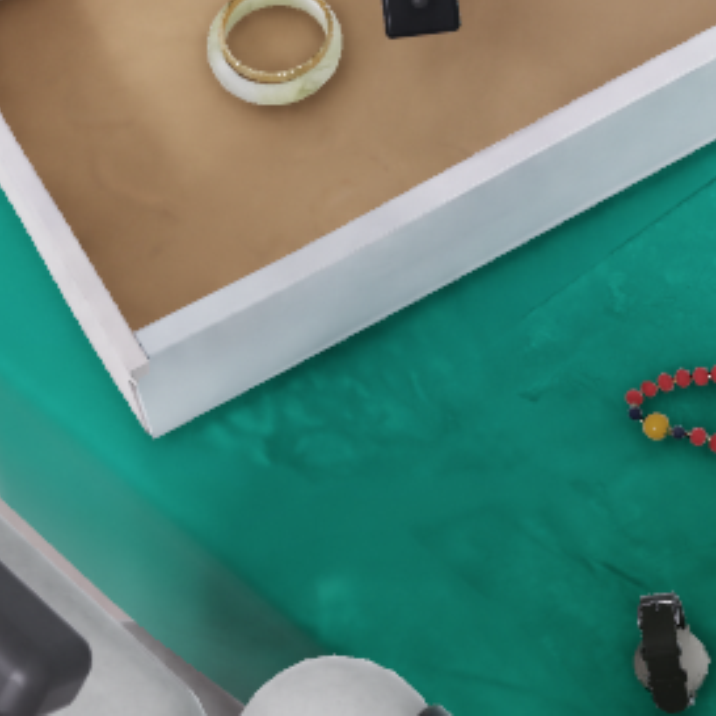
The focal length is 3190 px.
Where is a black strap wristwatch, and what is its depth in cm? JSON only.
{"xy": [688, 662], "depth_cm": 169.8}
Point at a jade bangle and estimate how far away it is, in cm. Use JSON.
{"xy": [255, 90], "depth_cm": 187.5}
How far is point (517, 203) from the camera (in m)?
1.781
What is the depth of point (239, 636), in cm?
180.9
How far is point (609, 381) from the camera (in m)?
1.787
